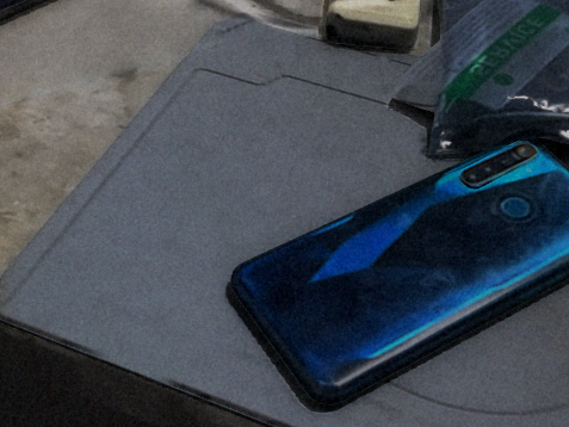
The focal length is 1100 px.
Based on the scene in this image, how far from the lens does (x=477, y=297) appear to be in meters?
0.44

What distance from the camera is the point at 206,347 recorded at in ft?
1.42

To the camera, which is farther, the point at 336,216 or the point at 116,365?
the point at 336,216

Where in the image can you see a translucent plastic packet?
[521, 11]

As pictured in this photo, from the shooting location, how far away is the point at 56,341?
436 mm

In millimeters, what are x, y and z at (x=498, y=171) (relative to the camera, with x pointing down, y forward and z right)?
(-19, 484, 95)

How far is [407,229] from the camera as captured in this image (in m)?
0.46

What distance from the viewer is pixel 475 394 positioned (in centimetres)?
41.7

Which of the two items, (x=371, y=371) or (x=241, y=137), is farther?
(x=241, y=137)

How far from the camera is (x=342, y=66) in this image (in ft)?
1.81

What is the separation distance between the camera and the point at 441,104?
514 mm

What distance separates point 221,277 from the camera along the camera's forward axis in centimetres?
45.7

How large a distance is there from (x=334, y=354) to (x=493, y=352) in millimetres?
63

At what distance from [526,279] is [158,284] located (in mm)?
150

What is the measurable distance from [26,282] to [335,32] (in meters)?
0.21

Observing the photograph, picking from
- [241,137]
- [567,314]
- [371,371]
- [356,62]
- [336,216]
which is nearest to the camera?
[371,371]

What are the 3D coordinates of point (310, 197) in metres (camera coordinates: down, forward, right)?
(-0.007, 0.489, 0.012)

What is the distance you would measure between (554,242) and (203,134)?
0.17 metres

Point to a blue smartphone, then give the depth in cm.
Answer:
(373, 314), 43.2 cm
